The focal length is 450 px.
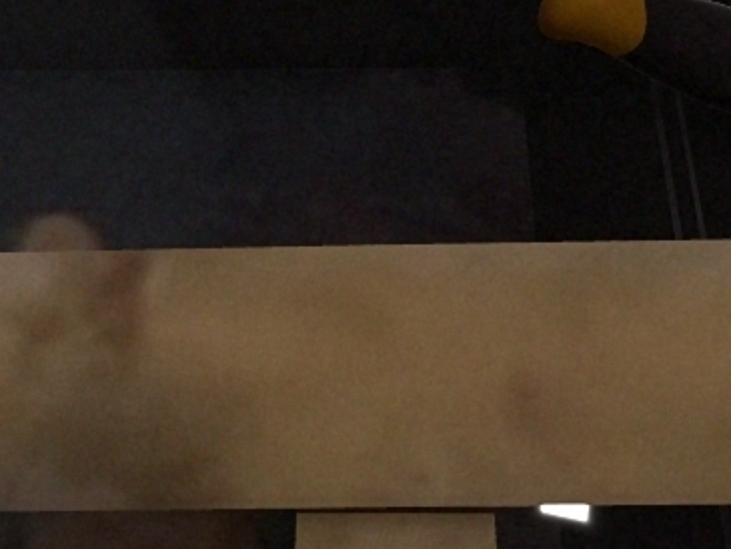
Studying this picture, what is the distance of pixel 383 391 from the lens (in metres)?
0.134

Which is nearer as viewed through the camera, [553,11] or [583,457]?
[583,457]

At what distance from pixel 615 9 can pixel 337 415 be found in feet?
0.568

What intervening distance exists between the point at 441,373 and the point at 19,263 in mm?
140

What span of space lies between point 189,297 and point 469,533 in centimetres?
11.4

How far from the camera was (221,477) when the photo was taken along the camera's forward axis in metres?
0.131

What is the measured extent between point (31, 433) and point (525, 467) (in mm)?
146

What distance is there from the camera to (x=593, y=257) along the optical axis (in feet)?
0.461

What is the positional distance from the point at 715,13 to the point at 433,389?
162 millimetres

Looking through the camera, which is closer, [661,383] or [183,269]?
[661,383]

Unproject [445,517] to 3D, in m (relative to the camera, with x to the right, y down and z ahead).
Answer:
(0.026, 0.075, 0.132)

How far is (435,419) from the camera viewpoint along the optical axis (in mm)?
131

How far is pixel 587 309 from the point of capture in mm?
136

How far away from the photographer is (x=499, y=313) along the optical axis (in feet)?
0.453

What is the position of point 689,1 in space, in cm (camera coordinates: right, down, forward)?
(11.6, -9.6, 15.4)

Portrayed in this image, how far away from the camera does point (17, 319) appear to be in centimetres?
15.0

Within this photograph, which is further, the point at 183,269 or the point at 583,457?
the point at 183,269

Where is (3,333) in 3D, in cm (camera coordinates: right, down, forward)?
(-11.1, 1.9, 14.9)

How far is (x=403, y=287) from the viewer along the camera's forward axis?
14.3cm

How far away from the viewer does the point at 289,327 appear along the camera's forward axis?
0.142 meters

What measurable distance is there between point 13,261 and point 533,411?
0.564 ft
